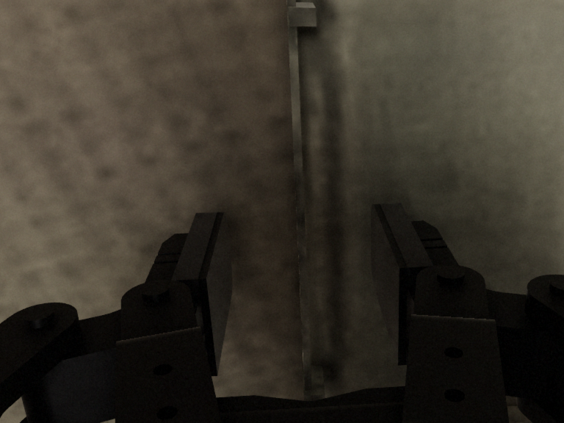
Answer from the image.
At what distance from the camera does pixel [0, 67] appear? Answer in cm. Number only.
16.3
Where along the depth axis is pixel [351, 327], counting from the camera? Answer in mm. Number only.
189
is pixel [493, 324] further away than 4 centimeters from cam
yes
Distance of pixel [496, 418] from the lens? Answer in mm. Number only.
73
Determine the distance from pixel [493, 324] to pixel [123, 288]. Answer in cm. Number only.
12.2
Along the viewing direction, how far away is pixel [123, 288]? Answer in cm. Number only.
18.7
